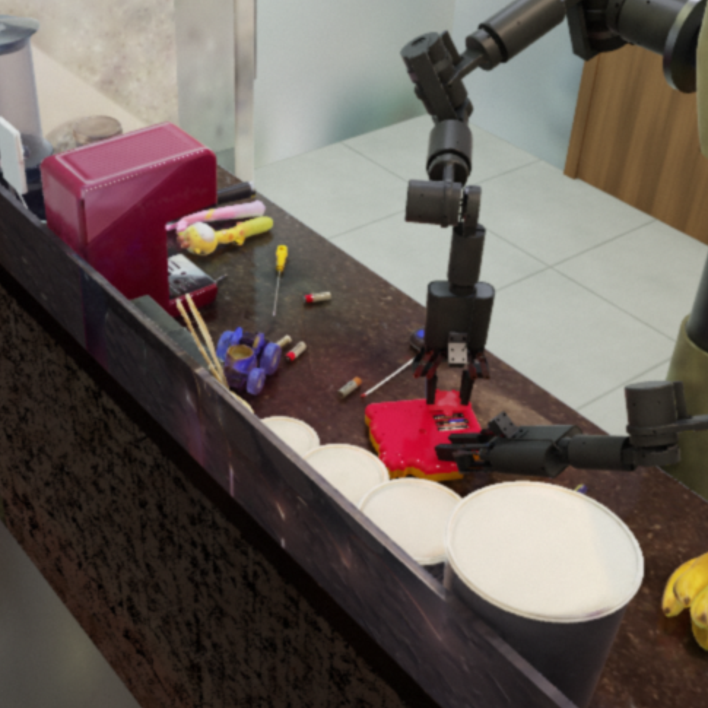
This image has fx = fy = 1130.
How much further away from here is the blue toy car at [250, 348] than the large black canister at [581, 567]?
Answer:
0.59 meters
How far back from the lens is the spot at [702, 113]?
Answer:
1.66 meters
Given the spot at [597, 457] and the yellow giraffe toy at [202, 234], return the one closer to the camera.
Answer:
the spot at [597, 457]
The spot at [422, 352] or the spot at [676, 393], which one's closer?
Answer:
the spot at [676, 393]
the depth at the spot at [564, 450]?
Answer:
1.52 meters
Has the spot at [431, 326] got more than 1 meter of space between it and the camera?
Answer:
yes
